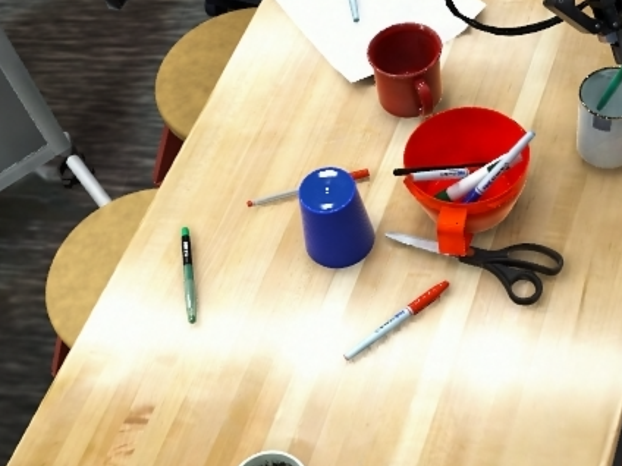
Query: depth from camera for the dark red mug at 417,53
[feet] A rough figure will do.
Result: 4 feet.
Query: Range to the spot at pixel 94,276, in feet? A rough figure will do.
Result: 5 feet.
Query: The spot at pixel 520,170 to the spot at pixel 483,5, how far, in feet? A rough figure will do.
Result: 1 foot.
